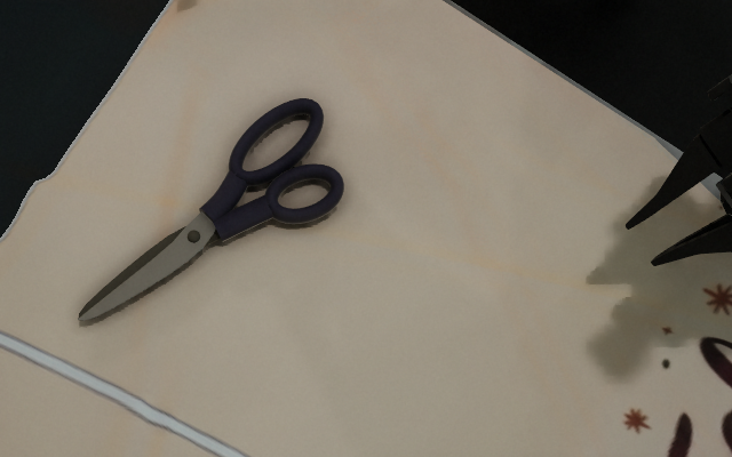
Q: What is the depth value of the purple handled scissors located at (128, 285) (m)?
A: 0.634 metres
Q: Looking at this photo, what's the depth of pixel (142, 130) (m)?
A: 0.672 metres
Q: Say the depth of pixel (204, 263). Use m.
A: 0.652 metres
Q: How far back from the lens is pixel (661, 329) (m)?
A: 0.670 metres
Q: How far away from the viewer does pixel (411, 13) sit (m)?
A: 0.713 metres
